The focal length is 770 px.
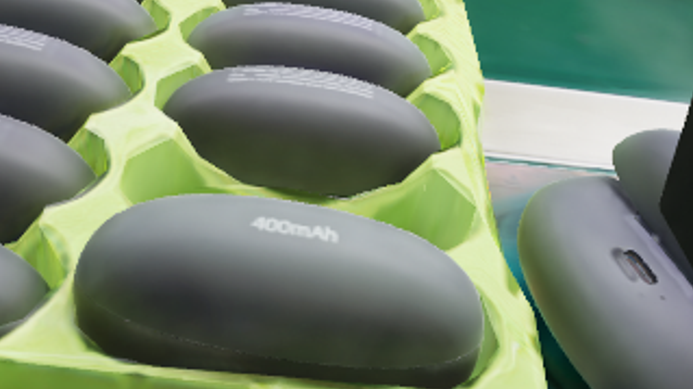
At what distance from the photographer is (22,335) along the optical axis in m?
0.12

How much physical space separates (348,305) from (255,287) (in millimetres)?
14

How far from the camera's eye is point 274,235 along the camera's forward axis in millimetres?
118

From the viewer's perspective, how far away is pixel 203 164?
0.17 m

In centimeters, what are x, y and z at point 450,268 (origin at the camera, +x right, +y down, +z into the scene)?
(1.7, 1.2, 12.5)

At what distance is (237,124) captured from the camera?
0.563ft

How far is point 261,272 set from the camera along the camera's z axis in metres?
0.12

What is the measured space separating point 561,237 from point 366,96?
0.05 m

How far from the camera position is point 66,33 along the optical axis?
0.19 m

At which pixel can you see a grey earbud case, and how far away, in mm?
(292,279), 116 mm

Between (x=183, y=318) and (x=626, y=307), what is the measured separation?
0.285ft

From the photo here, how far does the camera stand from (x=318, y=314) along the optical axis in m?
0.12

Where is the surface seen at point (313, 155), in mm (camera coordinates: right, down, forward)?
(-8, -9, 174)

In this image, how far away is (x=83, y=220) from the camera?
5.61 inches
